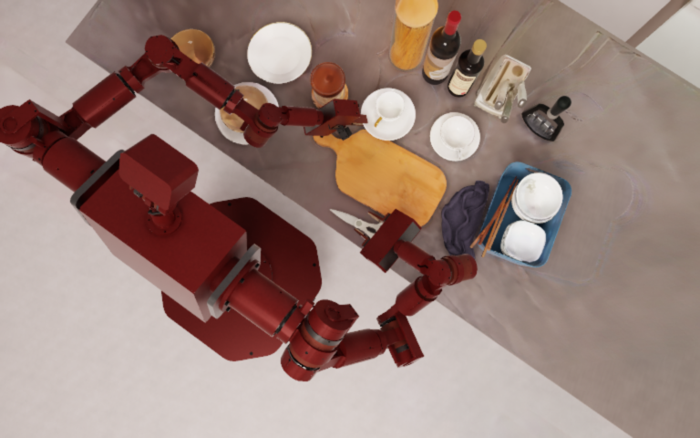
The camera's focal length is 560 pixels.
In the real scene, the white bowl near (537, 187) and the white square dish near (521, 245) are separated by 0.15 m, point to point.
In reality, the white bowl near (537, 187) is 0.11 m wide.
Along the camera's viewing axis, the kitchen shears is 1.50 m out.
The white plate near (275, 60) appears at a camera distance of 1.55 m.
